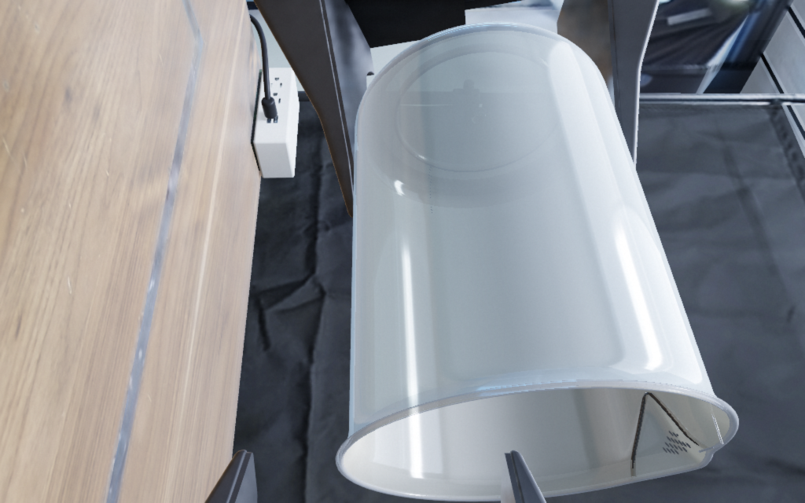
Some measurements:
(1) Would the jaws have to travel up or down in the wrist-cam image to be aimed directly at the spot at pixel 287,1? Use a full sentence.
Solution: For pointing at the spot at pixel 287,1, the required shift in the wrist image is up.
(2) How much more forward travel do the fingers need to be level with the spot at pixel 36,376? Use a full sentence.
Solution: Measured along the approach axis, the fingertips are short of the spot at pixel 36,376 by 165 mm.
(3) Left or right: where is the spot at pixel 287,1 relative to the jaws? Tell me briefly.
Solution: The spot at pixel 287,1 lies to the gripper's left.
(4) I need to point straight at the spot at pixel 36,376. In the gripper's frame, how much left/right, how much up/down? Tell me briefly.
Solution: You'd move 170 mm to the left and 85 mm down.
